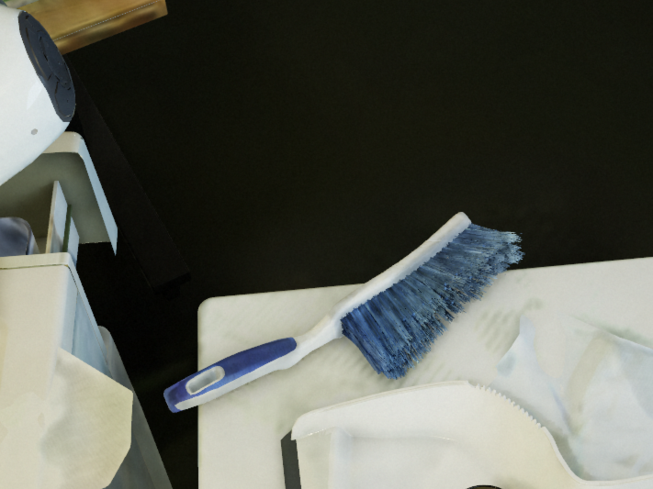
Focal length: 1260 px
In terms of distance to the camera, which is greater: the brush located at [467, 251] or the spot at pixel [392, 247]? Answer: The spot at pixel [392, 247] sits farther back.
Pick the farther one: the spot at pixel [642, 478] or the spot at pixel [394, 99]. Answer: The spot at pixel [394, 99], by depth.
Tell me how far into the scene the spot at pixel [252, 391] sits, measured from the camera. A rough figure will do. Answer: 1.0m from the camera.
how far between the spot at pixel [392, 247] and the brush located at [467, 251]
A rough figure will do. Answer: Best guess: 1.2m.
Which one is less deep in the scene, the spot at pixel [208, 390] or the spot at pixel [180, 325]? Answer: Should be the spot at pixel [208, 390].
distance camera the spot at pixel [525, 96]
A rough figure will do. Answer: The camera is 2.5m from the spot at pixel [525, 96].
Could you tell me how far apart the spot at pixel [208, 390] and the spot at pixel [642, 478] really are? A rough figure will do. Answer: About 0.3m, straight-line.
